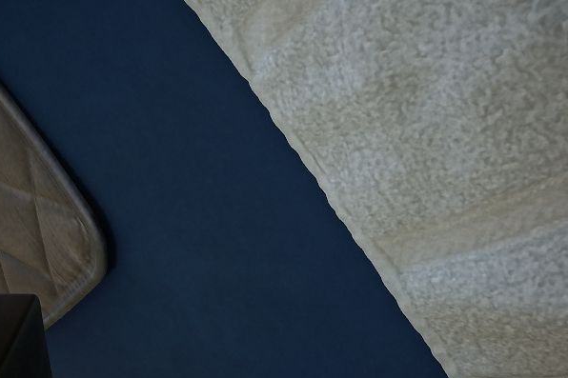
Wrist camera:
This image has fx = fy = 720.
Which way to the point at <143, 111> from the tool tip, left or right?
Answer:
Should be left.
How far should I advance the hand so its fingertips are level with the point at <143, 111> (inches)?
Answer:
7.1 in.
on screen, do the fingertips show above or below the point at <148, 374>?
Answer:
In the image, the fingertips are above the point at <148, 374>.
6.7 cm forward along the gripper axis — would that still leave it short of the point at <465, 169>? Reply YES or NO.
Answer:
YES.
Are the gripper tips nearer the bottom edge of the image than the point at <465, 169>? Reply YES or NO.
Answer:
YES.
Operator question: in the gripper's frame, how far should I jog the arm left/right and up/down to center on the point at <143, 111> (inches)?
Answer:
It's 2.3 in left and 1.1 in down.
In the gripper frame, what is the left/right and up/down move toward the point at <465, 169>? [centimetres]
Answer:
You'd move 5.3 cm right and 1.6 cm down.
